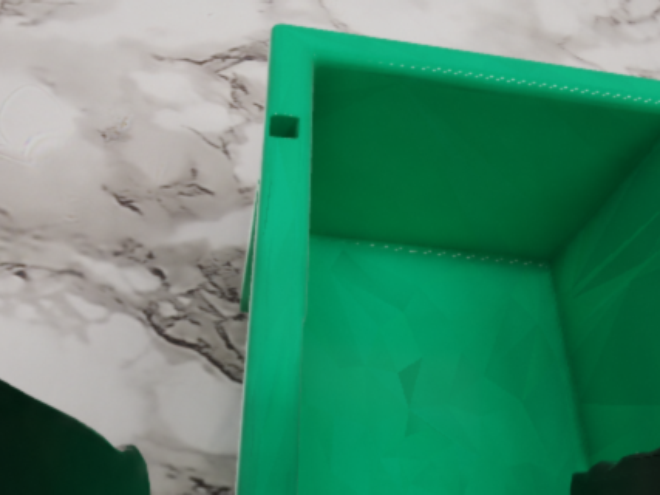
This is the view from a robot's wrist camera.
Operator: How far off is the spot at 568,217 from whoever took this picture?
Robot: 9.1 inches
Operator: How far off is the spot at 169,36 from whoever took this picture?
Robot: 11.2 inches
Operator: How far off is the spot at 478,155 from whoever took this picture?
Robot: 8.1 inches
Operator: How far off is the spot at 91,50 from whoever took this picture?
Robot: 10.7 inches
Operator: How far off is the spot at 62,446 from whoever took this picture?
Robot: 2.1 inches
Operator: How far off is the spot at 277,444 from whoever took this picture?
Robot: 4.8 inches
